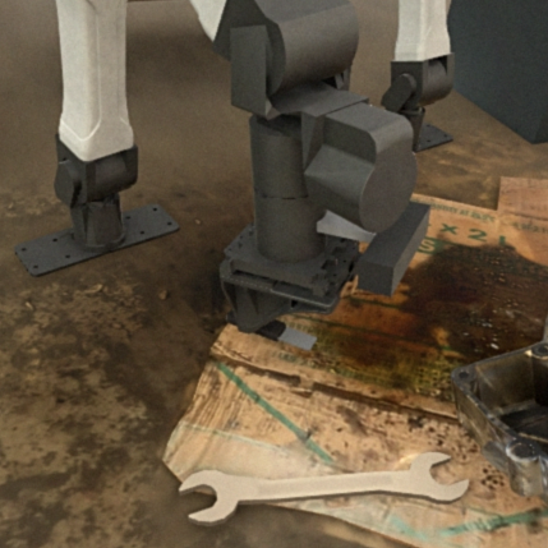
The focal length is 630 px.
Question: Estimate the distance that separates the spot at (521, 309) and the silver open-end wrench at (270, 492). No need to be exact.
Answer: 38 cm

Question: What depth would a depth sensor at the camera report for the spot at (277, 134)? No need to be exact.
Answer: 44 cm

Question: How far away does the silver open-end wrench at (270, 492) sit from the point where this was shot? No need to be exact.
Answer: 51 cm

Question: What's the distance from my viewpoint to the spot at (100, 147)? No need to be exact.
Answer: 67 cm

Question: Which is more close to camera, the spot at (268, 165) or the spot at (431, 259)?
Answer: the spot at (268, 165)

